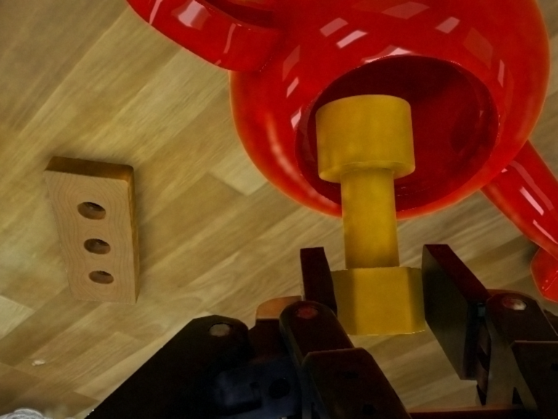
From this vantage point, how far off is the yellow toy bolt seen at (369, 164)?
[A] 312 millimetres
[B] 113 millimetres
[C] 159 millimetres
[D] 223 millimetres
[C] 159 millimetres
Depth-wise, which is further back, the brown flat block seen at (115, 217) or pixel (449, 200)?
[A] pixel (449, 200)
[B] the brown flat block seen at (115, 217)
[B] the brown flat block seen at (115, 217)
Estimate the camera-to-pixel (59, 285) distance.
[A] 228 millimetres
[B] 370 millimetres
[B] 370 millimetres
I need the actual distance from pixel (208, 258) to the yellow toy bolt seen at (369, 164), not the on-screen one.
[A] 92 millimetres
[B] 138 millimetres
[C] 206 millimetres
[C] 206 millimetres
